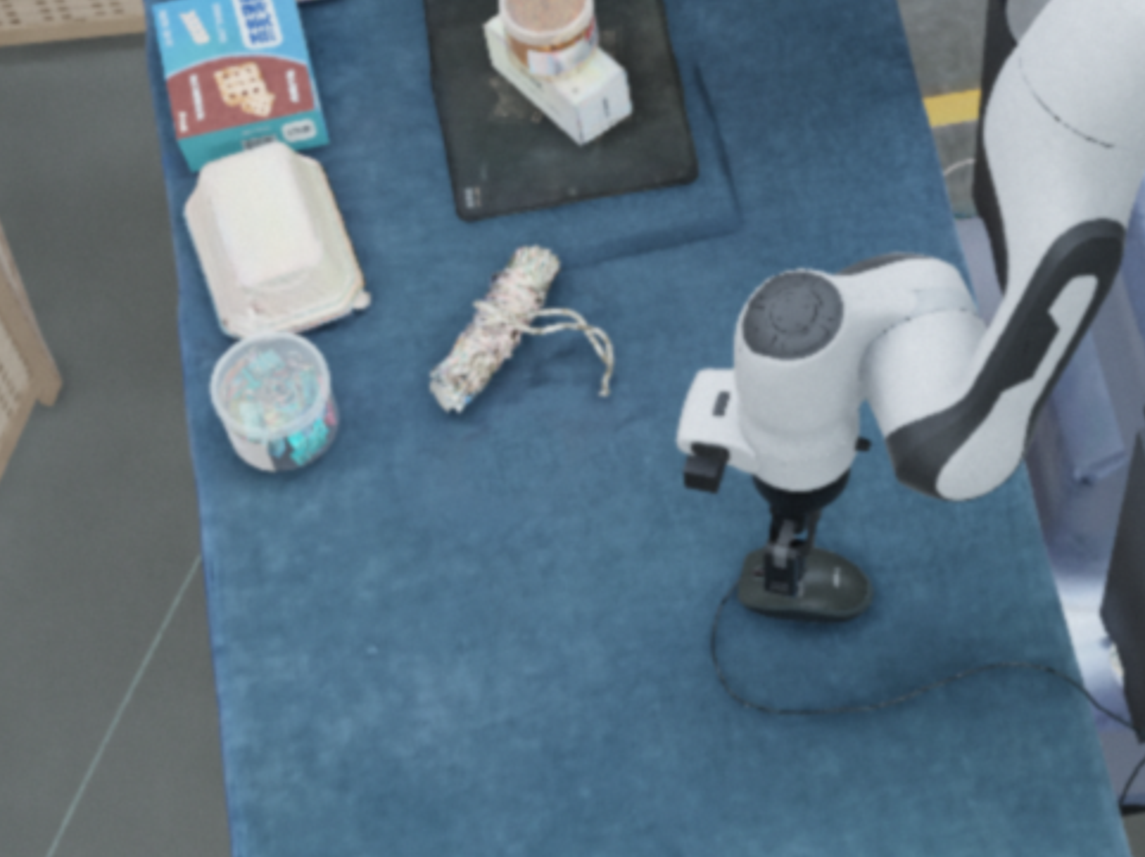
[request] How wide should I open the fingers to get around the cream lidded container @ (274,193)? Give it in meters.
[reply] Approximately 0.13 m
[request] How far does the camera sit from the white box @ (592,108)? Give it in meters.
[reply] Approximately 2.37 m
